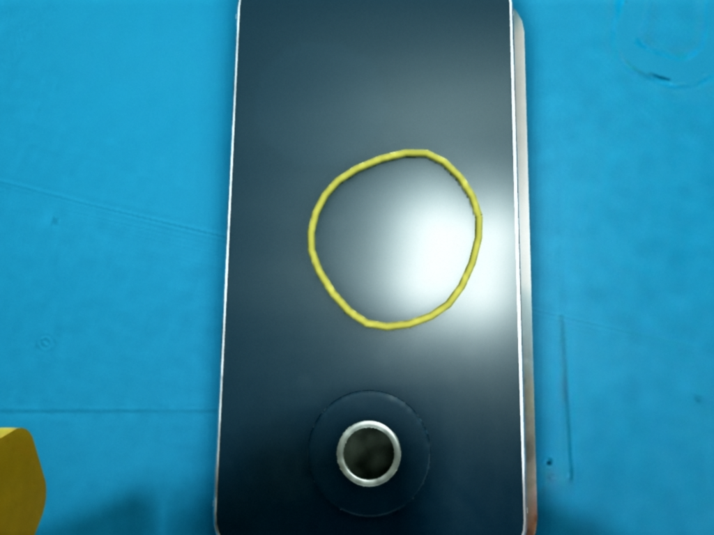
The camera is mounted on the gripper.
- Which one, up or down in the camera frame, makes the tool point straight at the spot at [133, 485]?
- The gripper, to aim squarely at the spot at [133, 485], must move in the image down.
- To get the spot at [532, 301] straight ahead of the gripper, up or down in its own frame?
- In the tool frame, the vertical direction toward the spot at [532, 301] is down.
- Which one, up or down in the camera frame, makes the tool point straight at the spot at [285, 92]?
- The gripper, to aim squarely at the spot at [285, 92], must move in the image up.
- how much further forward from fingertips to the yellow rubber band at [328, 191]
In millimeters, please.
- For the fingertips to be even with the yellow rubber band, the arm must advance 96 millimetres.
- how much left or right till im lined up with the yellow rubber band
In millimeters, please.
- The left/right displacement of the yellow rubber band relative to the tool tip is 13 millimetres left.
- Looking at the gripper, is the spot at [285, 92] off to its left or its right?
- For alignment with the spot at [285, 92], the direction of travel is left.
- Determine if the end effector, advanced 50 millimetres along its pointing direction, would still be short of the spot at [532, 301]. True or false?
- true
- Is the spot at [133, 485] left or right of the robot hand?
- The spot at [133, 485] lies to the gripper's left.
